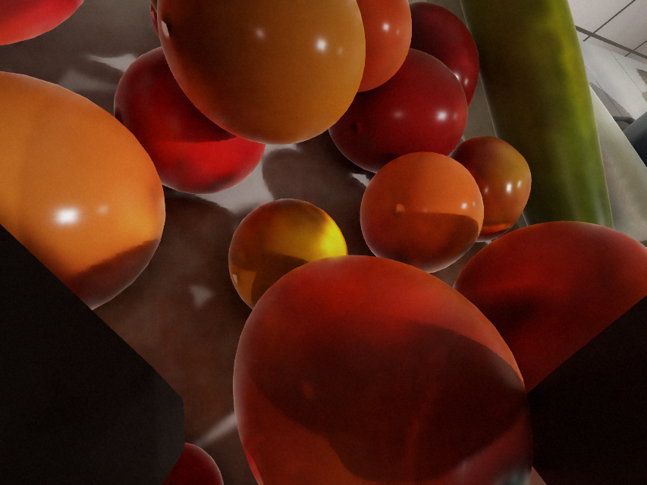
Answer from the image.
The depth of the tomato at (x=408, y=201) is 184mm.
By my estimate, the surface at (x=238, y=314) is 172mm from the camera.
Measured from the camera, the closer of the surface at (x=423, y=285) and the surface at (x=174, y=474) is the surface at (x=423, y=285).
The depth at the surface at (x=528, y=86) is 265mm.
Between the surface at (x=228, y=299) and the surface at (x=226, y=452), the more distant from the lens is the surface at (x=228, y=299).
